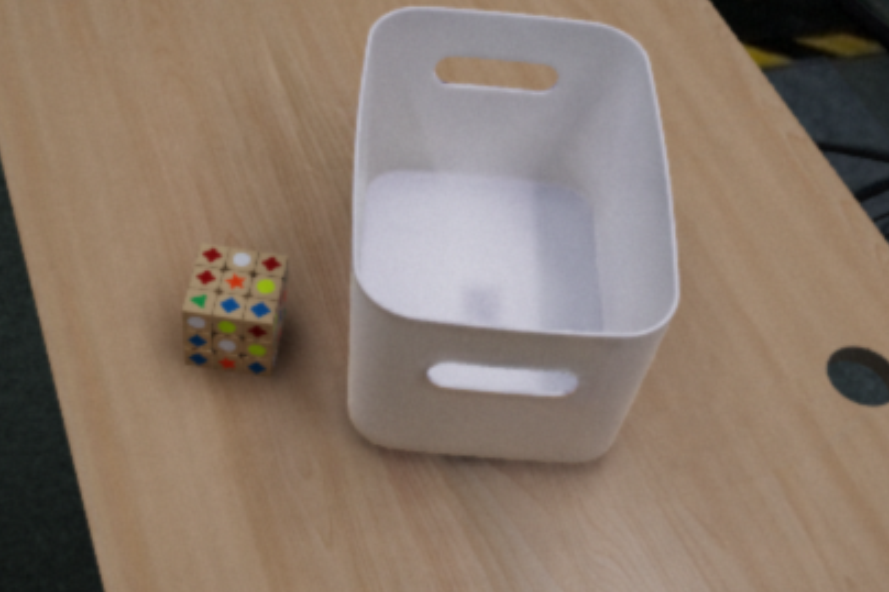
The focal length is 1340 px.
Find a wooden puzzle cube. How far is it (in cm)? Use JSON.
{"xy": [229, 337], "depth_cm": 83.1}
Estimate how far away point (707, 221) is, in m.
0.976
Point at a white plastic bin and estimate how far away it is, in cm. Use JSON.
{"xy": [518, 353], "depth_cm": 72.5}
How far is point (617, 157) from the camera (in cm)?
90.8
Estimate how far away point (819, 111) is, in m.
2.066
